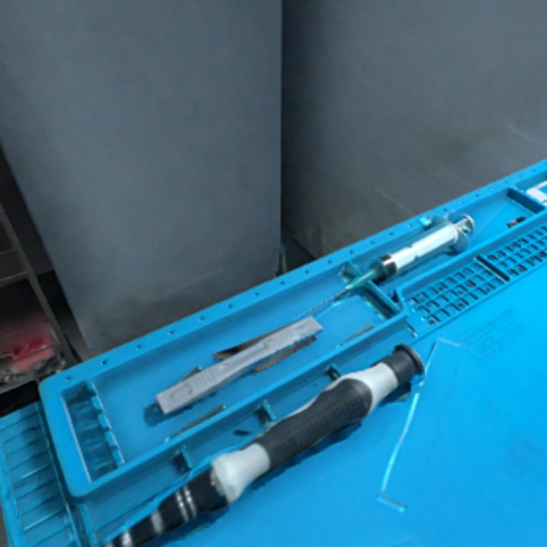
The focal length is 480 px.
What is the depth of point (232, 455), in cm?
17.0
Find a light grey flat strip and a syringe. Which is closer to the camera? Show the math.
Light grey flat strip: at (281, 343), depth ≈ 21.9 cm
Syringe: at (454, 240), depth ≈ 27.8 cm
Depths: 21.9 < 27.8
Closer: light grey flat strip
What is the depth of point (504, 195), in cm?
32.8
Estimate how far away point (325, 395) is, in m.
0.19
